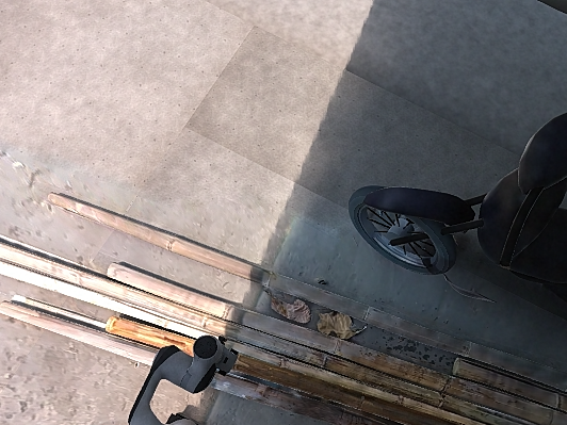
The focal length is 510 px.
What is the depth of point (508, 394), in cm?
222.2
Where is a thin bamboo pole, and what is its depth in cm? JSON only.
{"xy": [230, 343], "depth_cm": 218.8}
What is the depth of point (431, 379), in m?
2.194
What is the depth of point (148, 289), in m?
2.215
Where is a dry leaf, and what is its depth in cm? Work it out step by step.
Position in the image: (300, 313)
Endpoints: (271, 302), (312, 314)
Size in the image = sqrt((312 - 271)^2 + (314 - 302)^2) = 43 px
Physical size: about 19.2 cm
Depth = focal length * physical size / size in the image = 510 * 19.2 / 43 = 227.7 cm
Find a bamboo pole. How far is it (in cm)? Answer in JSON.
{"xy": [1, 247], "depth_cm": 219.5}
